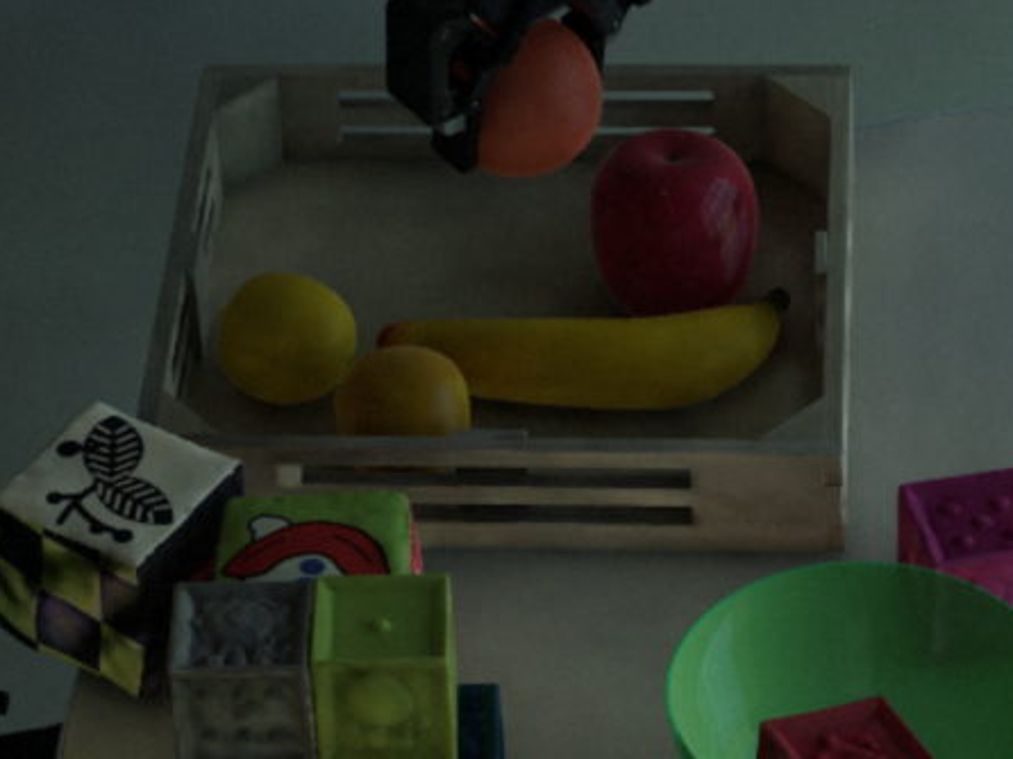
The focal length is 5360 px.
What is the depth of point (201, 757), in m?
2.108
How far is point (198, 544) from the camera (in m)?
2.221
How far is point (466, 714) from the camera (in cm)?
212.3
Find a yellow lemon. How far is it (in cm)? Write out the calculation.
Location: (305, 332)
Edge pixels: (218, 338), (356, 338)
Size in the image = 356 - 218 = 138 px
Actual size ≈ 6.1 cm
Distance = focal length × actual size / size in the image = 5360 × 6.1 / 138 = 236.9 cm
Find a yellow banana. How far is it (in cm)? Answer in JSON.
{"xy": [500, 351], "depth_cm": 234.1}
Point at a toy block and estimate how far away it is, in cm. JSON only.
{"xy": [382, 653], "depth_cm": 208.2}
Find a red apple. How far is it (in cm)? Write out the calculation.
Location: (684, 255)
Edge pixels: (590, 232), (758, 208)
Size in the image = √((758 - 590)² + (232 - 208)²) = 170 px
Actual size ≈ 7.5 cm
Distance = focal length × actual size / size in the image = 5360 × 7.5 / 170 = 236.5 cm
